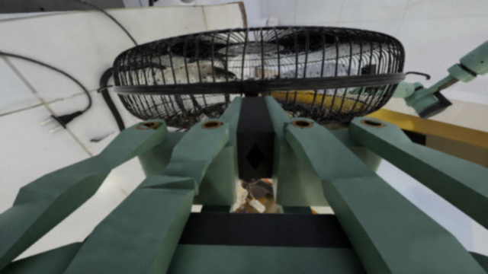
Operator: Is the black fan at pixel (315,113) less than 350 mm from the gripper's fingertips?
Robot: yes
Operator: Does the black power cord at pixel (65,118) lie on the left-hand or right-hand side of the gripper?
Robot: left
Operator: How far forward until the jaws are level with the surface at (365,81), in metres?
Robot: about 0.029 m
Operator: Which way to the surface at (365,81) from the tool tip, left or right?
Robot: right
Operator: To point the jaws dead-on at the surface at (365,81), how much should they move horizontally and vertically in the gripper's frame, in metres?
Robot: right 0.082 m, then up 0.016 m
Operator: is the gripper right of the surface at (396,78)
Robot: no
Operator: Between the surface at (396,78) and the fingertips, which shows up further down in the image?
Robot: the fingertips
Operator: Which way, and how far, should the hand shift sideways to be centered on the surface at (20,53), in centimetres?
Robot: left 39.2 cm
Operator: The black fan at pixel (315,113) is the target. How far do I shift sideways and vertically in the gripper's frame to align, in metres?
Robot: right 0.111 m, then down 0.058 m
